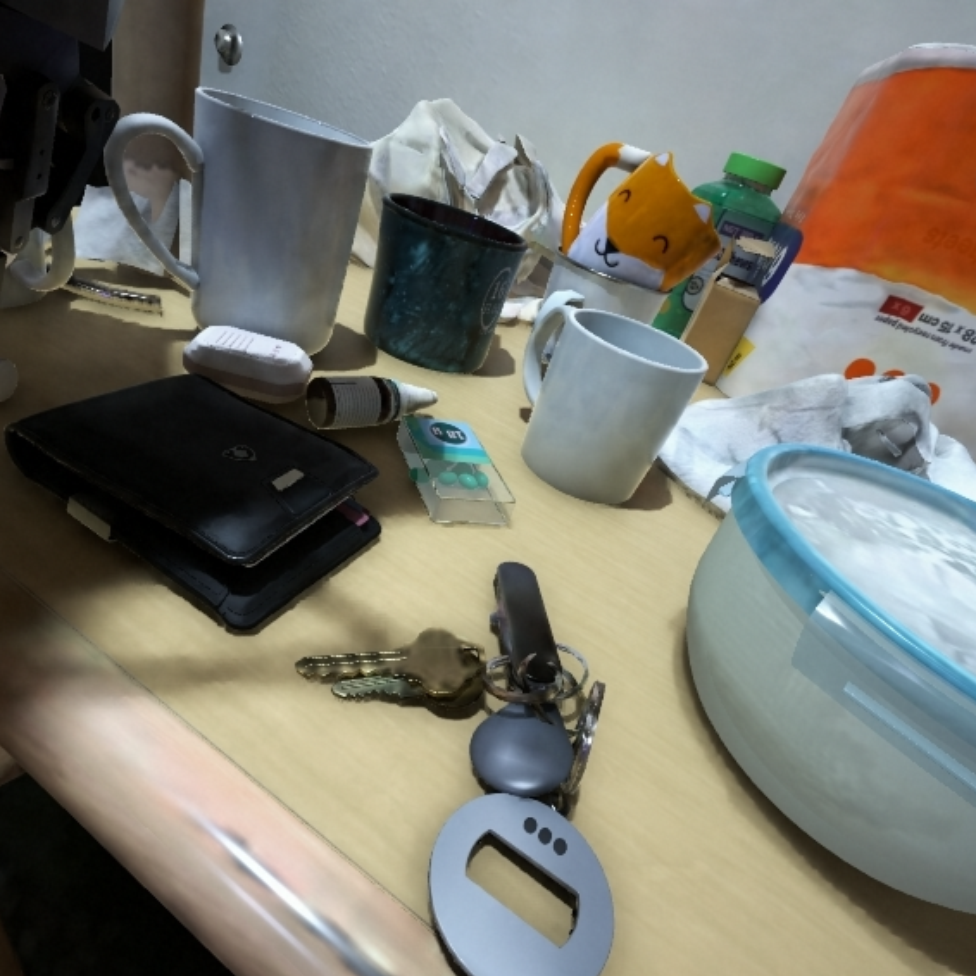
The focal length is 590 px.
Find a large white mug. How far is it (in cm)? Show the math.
Pixel: (294, 235)
Opposite edges: (197, 325), (253, 98)
Span in pixels = sqrt((253 - 197)^2 + (325 - 98)^2) = 234 px
Actual span ≈ 13.0 cm
Distance from the camera = focal length * actual span / span in pixels = 590 * 13.0 / 234 = 32.8 cm
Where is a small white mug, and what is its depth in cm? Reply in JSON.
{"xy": [630, 395], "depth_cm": 28.3}
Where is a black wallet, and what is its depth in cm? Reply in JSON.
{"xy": [202, 497], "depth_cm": 19.0}
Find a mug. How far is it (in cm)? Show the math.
Pixel: (421, 288)
Opposite edges: (374, 266), (501, 308)
Span in pixels = sqrt((501 - 374)^2 + (308 - 266)^2) = 134 px
Actual span ≈ 9.1 cm
Distance from the camera = focal length * actual span / span in pixels = 590 * 9.1 / 134 = 40.1 cm
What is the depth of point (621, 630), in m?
0.241
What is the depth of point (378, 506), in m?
0.262
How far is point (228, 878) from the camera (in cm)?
13.4
